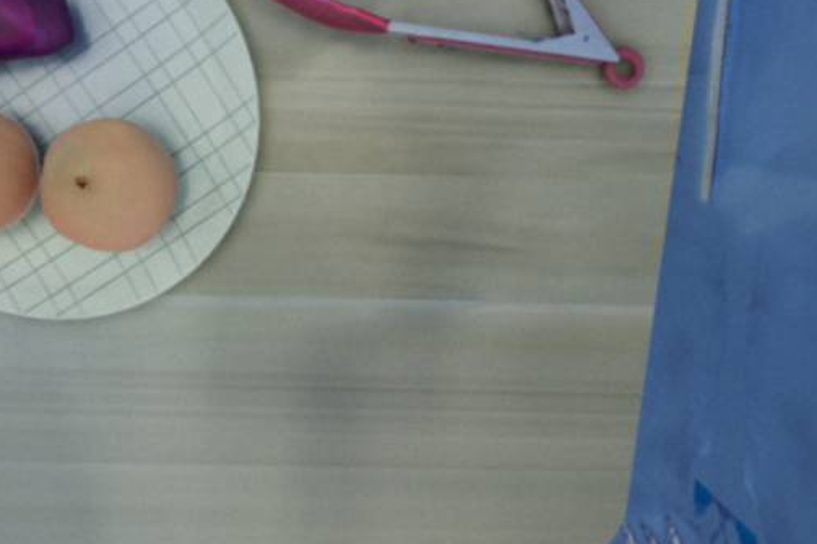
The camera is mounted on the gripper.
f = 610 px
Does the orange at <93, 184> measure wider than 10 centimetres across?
no
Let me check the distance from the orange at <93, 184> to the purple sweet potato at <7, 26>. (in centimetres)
9.4 centimetres
